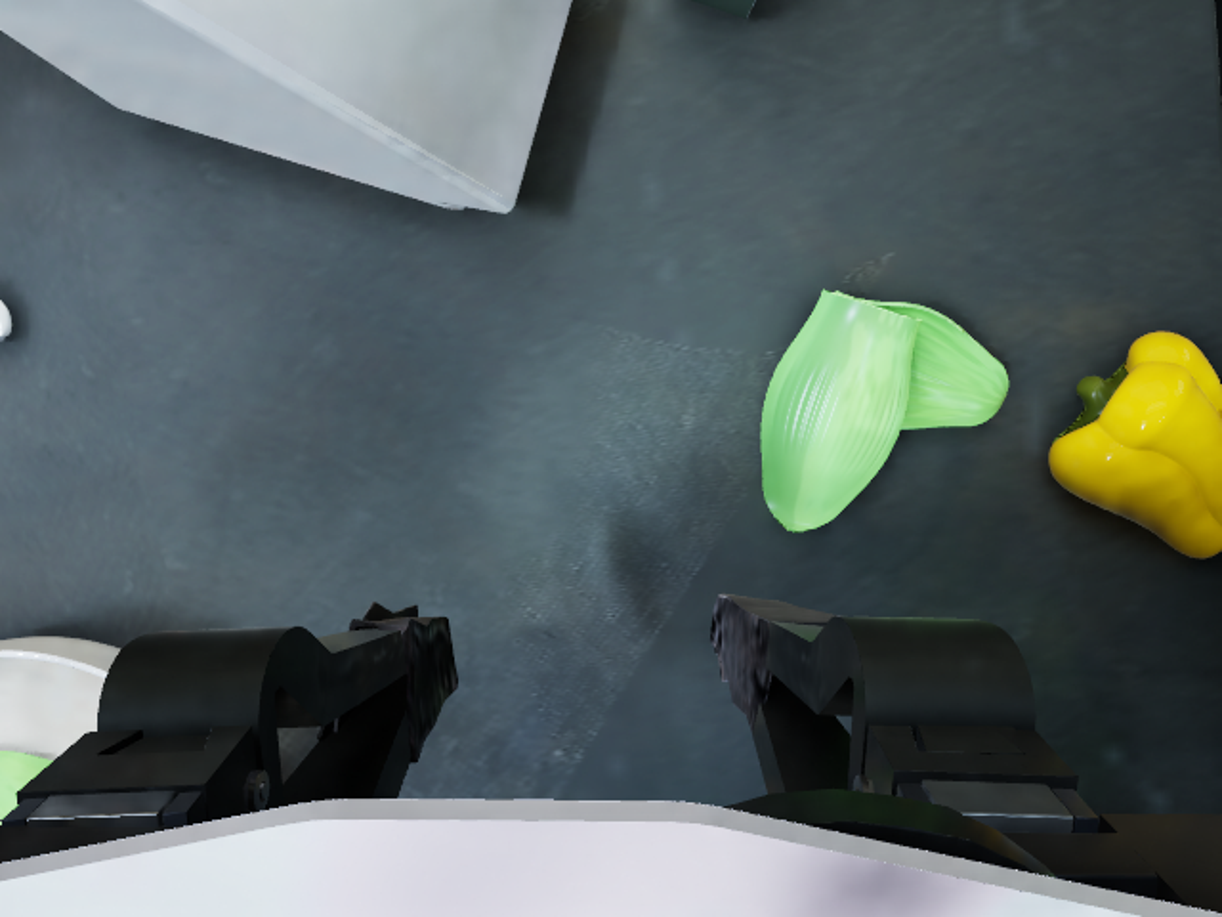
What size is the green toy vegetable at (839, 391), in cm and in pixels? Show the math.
True span ≈ 6.4 cm
Opposite edges: (795, 532), (867, 303)
Span in the image = √((867 − 795)² + (532 − 303)²) = 240 px
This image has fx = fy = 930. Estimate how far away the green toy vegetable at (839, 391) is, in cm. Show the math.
Depth = focal length × true span / span in the image = 930 × 6.4 / 240 = 24.8 cm
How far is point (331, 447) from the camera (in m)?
0.251
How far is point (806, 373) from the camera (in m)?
0.245
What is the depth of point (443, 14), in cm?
19.2
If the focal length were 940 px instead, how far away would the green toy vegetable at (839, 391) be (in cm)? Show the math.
Depth = focal length × true span / span in the image = 940 × 6.4 / 240 = 25.1 cm
